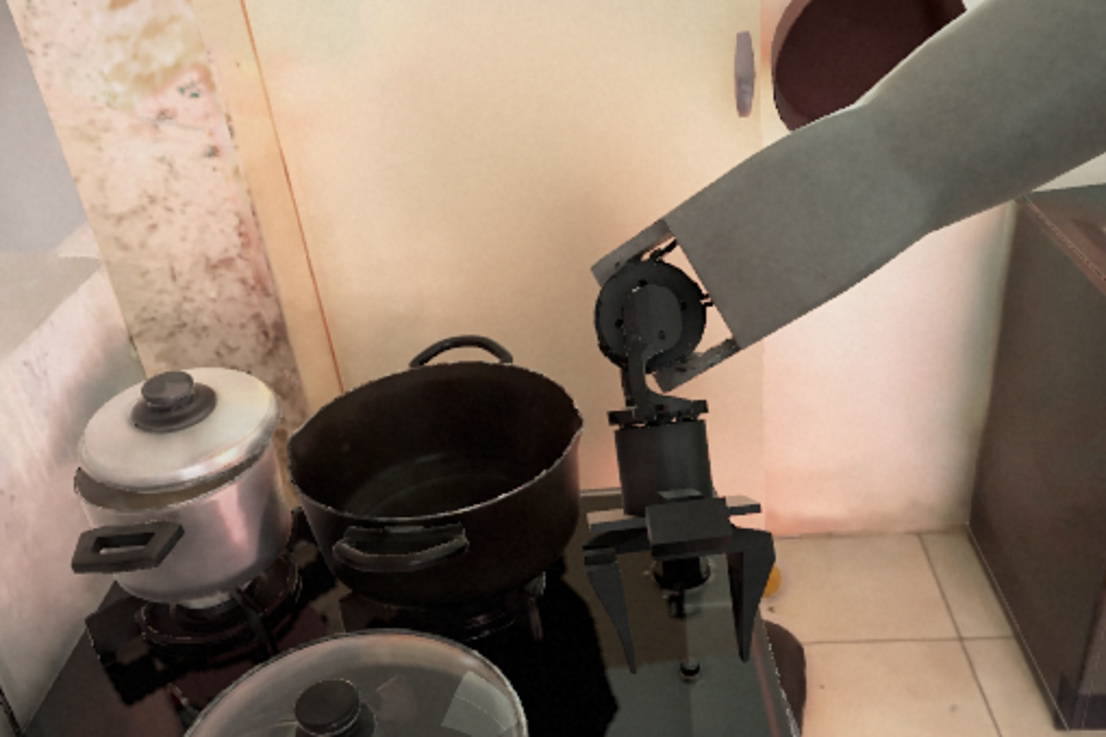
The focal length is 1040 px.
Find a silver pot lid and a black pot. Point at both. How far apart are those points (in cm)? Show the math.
Silver pot lid: pixel (155, 418), depth ~ 84.6 cm
Black pot: pixel (381, 514), depth ~ 91.6 cm
Difference across the image ~ 19.4 cm
Depth difference = 91.6 - 84.6 = 7.0 cm
Distance = sqrt(difference across the image**2 + depth difference**2) = sqrt(19.4**2 + 7.0**2) = 20.6 cm
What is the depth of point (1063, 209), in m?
1.734
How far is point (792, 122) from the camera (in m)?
1.690
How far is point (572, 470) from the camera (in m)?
0.791
